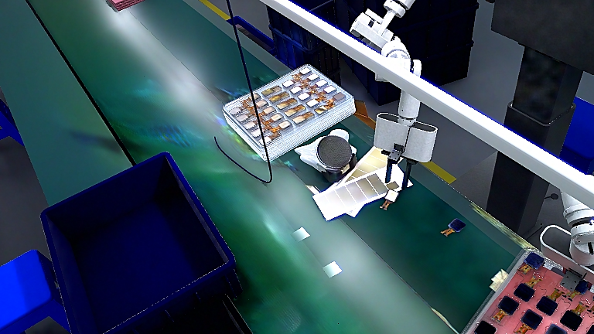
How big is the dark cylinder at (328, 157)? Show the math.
Real span ~ 15.1 cm
Edge pixels: (319, 138), (340, 180)
Apparent span = sqrt((340 - 319)**2 + (180 - 138)**2) = 47 px
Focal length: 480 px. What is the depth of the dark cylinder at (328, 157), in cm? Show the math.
Depth = focal length * real span / apparent span = 480 * 15.1 / 47 = 154.2 cm
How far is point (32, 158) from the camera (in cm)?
179.5
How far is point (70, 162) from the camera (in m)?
1.75
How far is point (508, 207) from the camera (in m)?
1.68
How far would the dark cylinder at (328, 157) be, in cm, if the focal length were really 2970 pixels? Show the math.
Depth = focal length * real span / apparent span = 2970 * 15.1 / 47 = 954.2 cm
